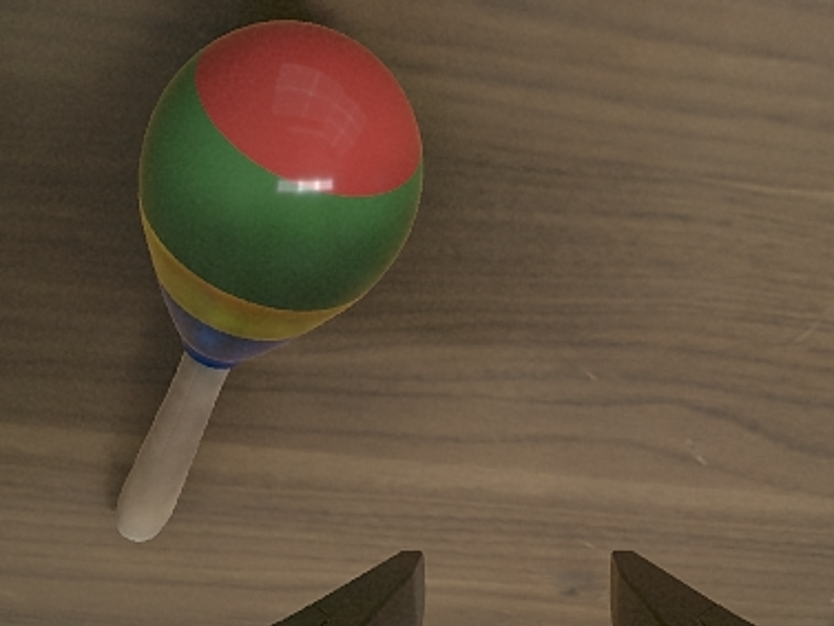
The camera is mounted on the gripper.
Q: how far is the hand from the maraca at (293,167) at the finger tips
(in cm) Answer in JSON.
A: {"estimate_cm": 8.5}
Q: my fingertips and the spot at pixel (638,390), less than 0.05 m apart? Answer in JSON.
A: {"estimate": false}
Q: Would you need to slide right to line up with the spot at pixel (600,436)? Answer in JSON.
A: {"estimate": true}
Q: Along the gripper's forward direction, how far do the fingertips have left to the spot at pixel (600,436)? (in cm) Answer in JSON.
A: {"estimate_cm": 11.4}
